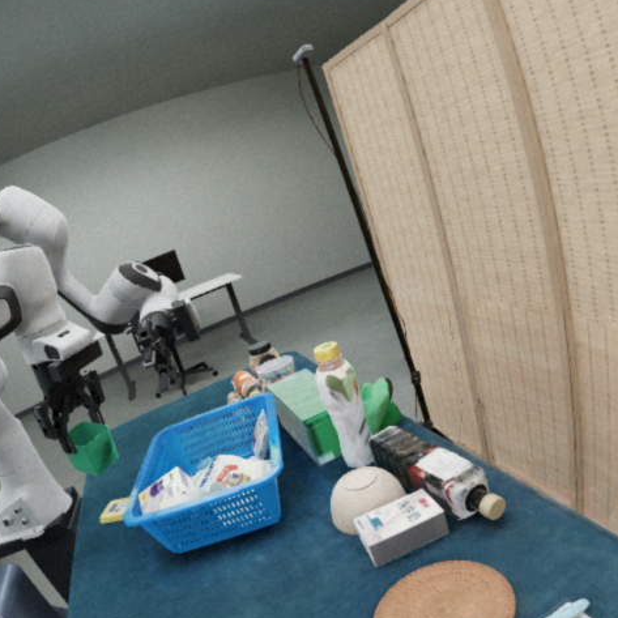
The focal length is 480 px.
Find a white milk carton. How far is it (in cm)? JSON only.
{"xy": [416, 531], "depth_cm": 56.6}
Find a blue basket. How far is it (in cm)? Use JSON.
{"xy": [169, 444], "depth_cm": 92.1}
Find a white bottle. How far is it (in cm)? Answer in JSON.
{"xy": [341, 380], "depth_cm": 73.3}
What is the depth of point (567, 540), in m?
0.504
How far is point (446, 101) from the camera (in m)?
1.229
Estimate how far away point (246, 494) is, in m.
0.660
